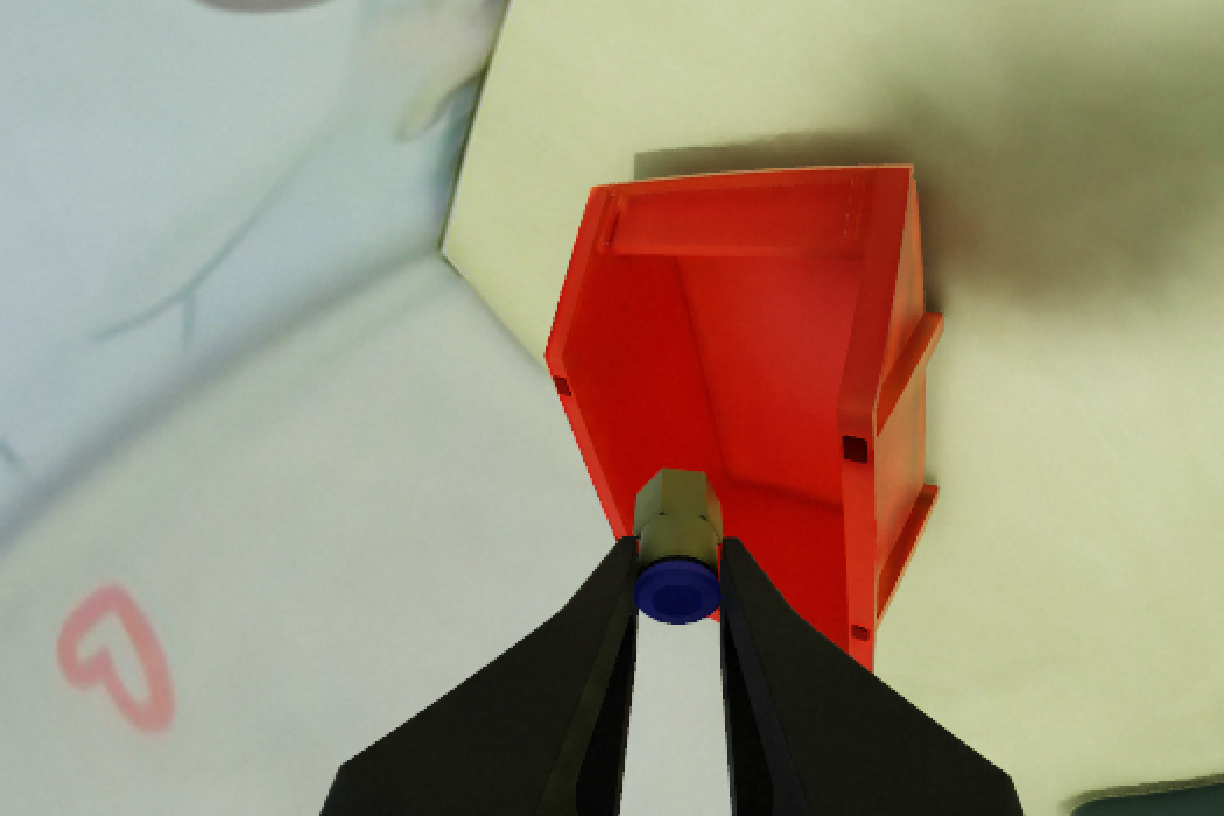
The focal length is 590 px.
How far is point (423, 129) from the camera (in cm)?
25.3
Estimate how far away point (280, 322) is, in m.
0.26
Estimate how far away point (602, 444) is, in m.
0.20
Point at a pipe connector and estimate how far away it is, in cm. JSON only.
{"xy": [691, 579], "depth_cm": 9.5}
